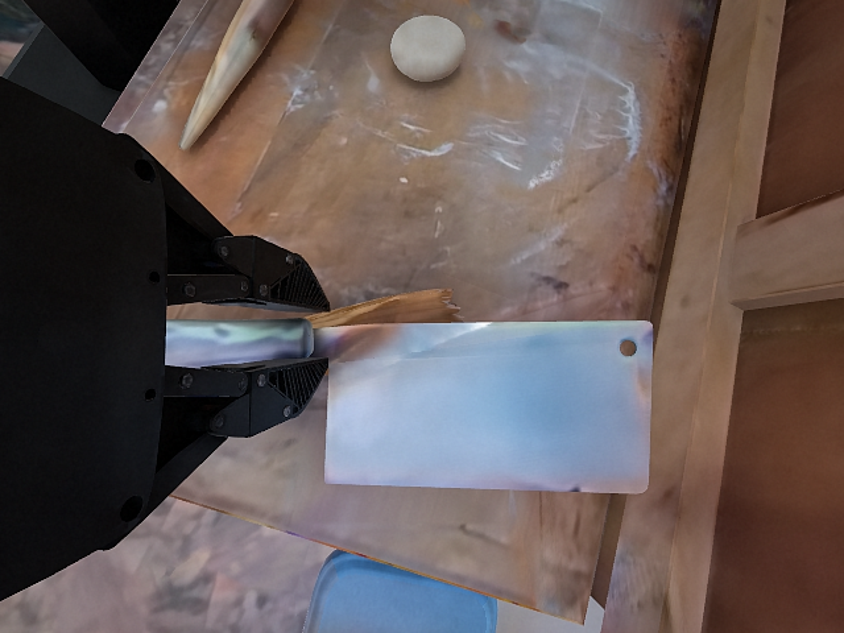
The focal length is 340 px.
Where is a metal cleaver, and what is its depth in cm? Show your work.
Position in the image: (569, 416)
Edge pixels: (407, 486), (409, 323)
Size in pixels = √((409 − 407)² + (486 − 323)²) = 163 px
True size ≈ 8.9 cm
Distance from the camera = focal length × true size / size in pixels = 340 × 8.9 / 163 = 18.6 cm
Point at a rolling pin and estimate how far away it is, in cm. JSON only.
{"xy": [247, 49], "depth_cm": 30.7}
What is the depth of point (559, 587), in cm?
28.3
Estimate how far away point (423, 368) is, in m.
0.19
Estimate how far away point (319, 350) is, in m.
0.19
